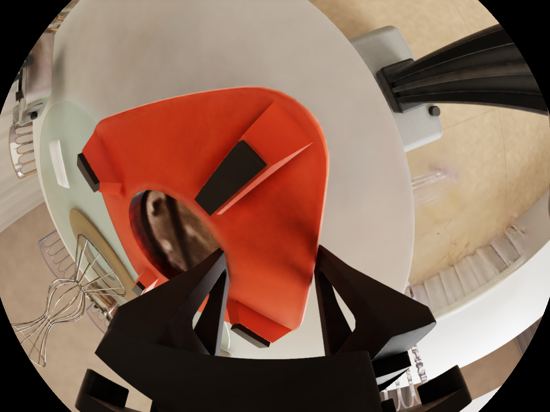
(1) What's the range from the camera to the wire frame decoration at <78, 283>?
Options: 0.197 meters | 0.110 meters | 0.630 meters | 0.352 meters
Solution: 0.352 meters
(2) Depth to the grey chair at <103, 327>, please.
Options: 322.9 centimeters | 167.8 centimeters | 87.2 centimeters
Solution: 87.2 centimeters
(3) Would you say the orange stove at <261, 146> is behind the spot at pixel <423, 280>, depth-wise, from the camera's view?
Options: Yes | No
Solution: No
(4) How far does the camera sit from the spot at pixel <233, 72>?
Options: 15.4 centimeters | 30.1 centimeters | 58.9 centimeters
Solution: 15.4 centimeters
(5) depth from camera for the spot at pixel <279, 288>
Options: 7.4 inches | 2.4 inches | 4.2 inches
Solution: 4.2 inches
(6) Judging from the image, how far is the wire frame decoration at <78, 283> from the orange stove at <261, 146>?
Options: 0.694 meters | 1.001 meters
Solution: 0.694 meters
